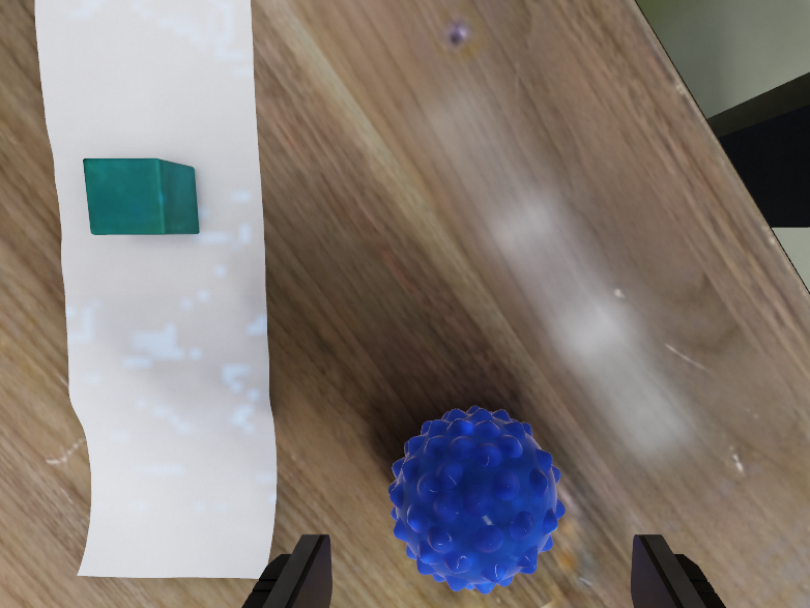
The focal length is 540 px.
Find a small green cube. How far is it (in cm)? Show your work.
Pixel: (131, 181)
Opposite edges: (141, 158), (141, 235)
Span in pixels = 235 - 158 = 77 px
Actual span ≈ 2.6 cm
Distance = focal length * actual span / span in pixels = 540 * 2.6 / 77 = 18.2 cm
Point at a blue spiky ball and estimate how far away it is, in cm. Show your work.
Pixel: (446, 512)
Opposite edges: (435, 419), (513, 576)
Span in pixels = sqrt((513 - 435)^2 + (576 - 419)^2) = 175 px
Actual span ≈ 5.8 cm
Distance = focal length * actual span / span in pixels = 540 * 5.8 / 175 = 17.9 cm
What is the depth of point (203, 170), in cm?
21.0
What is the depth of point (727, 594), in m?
0.24
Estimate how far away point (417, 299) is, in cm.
22.0
